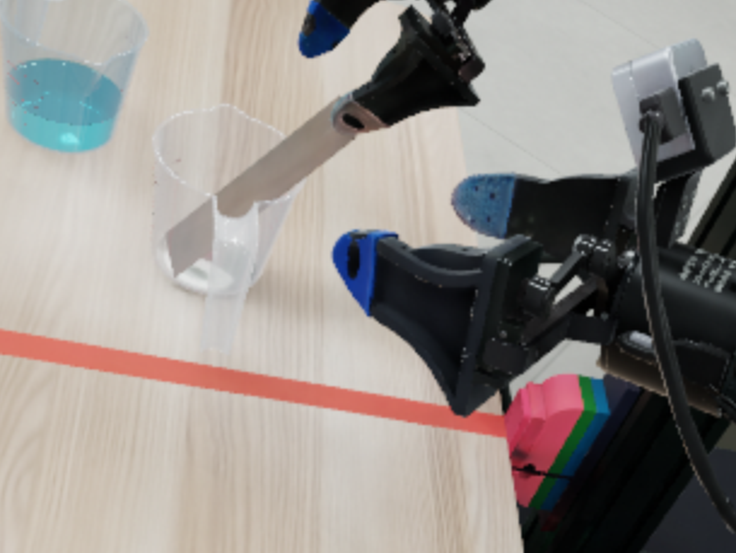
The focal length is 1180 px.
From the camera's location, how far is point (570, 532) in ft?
2.56

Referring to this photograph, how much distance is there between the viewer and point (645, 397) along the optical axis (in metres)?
0.70

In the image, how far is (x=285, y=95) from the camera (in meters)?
0.98

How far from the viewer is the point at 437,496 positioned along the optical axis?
698 mm

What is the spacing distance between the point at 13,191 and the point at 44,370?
0.525 ft

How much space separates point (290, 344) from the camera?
0.76 m

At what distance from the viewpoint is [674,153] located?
40.7 centimetres

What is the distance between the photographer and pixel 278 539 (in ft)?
2.11

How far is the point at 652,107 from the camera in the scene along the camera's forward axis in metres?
0.39

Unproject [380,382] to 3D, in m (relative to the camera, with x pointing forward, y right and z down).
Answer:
(0.759, 0.008, 0.069)

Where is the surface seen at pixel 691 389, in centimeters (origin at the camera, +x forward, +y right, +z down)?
(42.2, 11.8, 4.1)
